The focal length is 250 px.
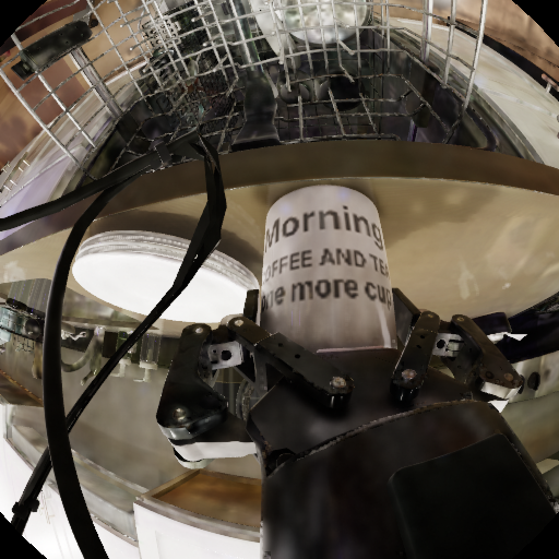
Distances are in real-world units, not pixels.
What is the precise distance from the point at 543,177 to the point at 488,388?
0.193 m

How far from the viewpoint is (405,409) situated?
6.6 cm

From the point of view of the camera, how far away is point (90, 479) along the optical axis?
0.430 m

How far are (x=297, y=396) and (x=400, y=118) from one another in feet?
1.903

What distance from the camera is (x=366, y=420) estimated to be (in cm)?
6.4

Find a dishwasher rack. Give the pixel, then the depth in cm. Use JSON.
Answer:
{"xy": [263, 105], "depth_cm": 31.5}

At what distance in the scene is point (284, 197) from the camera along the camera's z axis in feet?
0.493

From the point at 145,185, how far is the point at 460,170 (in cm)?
23.2

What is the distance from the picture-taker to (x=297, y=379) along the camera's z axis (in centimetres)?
7.9

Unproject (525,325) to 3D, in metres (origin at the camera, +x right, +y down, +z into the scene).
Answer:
(0.781, 0.147, 0.510)

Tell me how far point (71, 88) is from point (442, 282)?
150.6 cm

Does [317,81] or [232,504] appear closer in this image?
[232,504]

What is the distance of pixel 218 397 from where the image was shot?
0.237 feet

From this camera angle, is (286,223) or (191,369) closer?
(191,369)

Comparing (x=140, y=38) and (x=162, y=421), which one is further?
(x=140, y=38)

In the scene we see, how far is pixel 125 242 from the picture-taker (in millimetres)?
153

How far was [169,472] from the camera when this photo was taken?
0.613 meters

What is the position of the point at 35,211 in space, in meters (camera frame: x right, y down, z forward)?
(-0.090, -0.025, 0.059)
